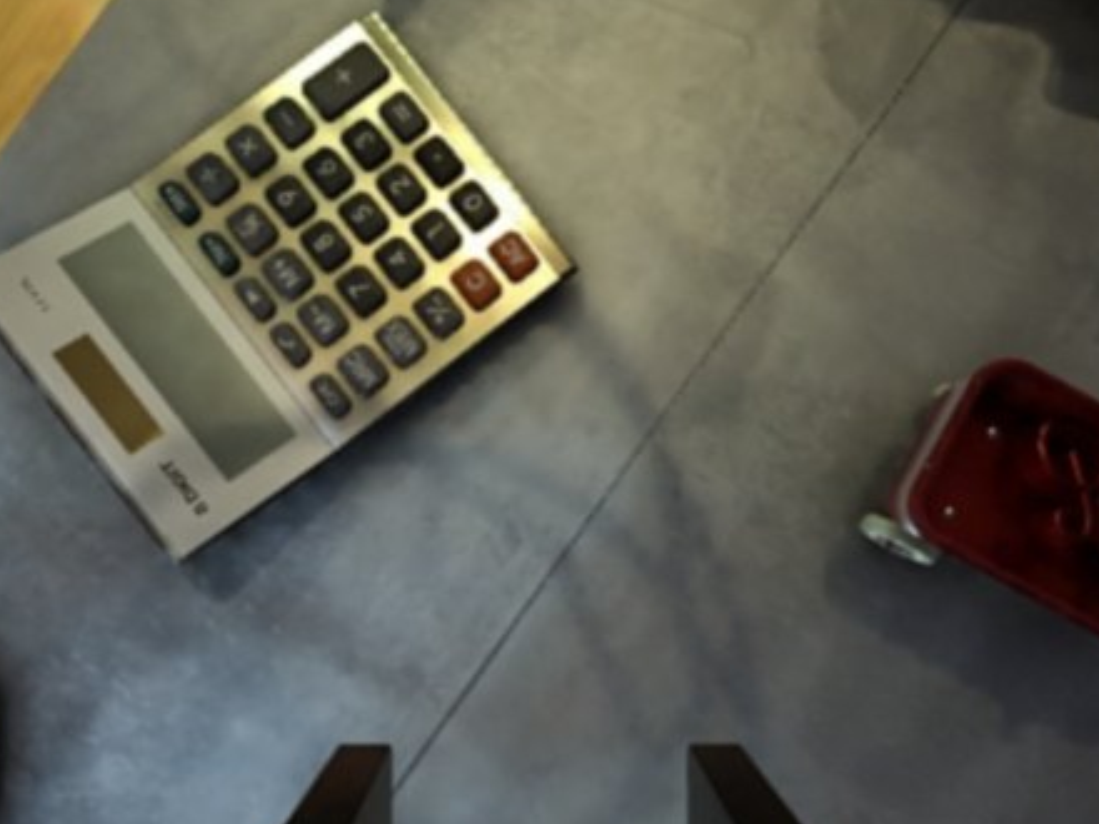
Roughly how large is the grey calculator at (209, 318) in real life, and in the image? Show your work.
Real span ≈ 14.1 cm
Opposite edges: (67, 426), (466, 127)
Span in pixels = sqrt((466 - 67)^2 + (426 - 127)^2) = 499 px
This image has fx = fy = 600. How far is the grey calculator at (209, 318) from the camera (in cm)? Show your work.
Depth = focal length * real span / span in pixels = 600 * 14.1 / 499 = 17.0 cm
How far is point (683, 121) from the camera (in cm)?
18.9
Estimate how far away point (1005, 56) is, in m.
0.19
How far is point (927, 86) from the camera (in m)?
0.19
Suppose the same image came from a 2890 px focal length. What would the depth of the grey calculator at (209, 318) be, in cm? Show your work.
Depth = focal length * real span / span in pixels = 2890 * 14.1 / 499 = 81.7 cm
